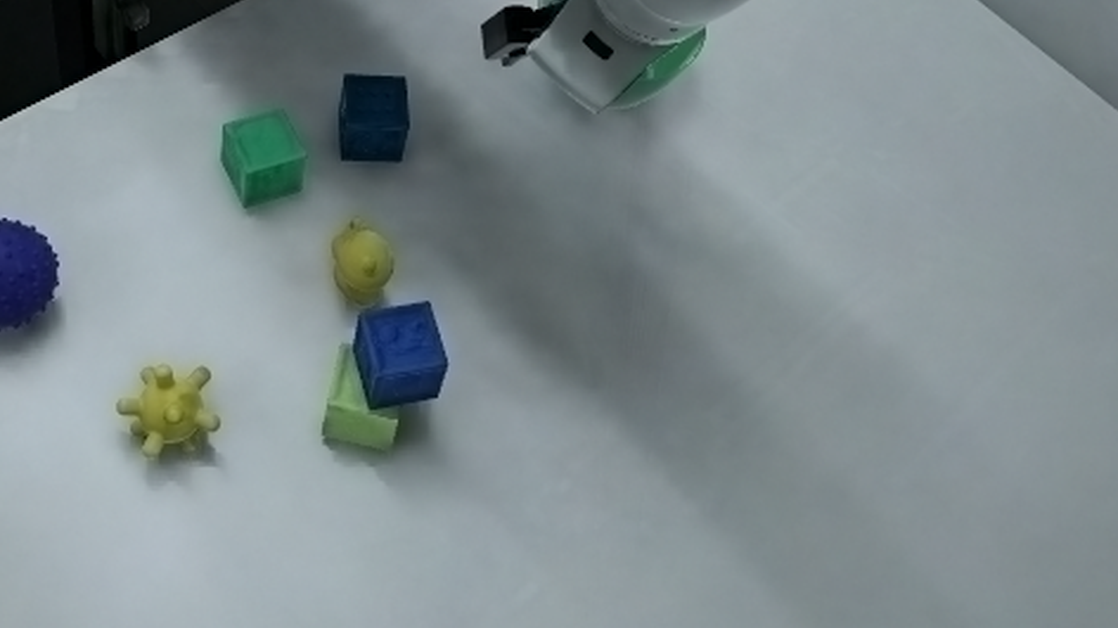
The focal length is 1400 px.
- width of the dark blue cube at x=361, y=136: 6.3 centimetres
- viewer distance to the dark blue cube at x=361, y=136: 118.7 centimetres
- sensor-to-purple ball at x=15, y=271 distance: 103.1 centimetres
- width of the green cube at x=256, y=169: 7.2 centimetres
